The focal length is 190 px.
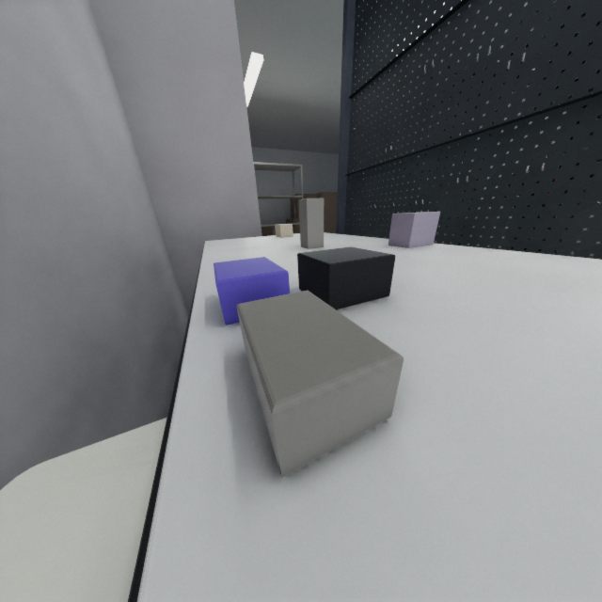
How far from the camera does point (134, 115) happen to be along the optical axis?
0.832 metres

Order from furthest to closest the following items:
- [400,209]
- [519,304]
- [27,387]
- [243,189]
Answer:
[243,189], [400,209], [27,387], [519,304]

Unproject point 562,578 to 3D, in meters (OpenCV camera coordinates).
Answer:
(0.063, 0.067, 0.047)

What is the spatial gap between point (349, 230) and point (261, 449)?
1131 mm

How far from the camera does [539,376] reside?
0.334 ft

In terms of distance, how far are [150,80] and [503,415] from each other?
1.429 metres

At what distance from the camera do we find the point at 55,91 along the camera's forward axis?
0.394m

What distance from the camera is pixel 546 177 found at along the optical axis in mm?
437

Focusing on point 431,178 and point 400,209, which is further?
point 400,209

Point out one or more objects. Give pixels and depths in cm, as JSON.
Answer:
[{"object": "pale lilac box", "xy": [421, 234], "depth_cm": 47.4}, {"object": "tall grey box", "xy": [312, 234], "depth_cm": 52.2}, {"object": "black box", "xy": [341, 288], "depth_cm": 17.5}]

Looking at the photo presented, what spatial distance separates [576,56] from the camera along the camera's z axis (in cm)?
37.7

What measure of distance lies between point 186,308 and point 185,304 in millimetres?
25

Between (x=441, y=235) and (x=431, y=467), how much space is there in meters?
0.784

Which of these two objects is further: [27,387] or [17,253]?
[17,253]

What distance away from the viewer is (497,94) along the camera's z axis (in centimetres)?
47.9

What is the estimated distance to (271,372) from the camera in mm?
64

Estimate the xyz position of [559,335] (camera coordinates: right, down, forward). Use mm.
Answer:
(179, 24, 133)

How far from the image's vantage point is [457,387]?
9.8 cm
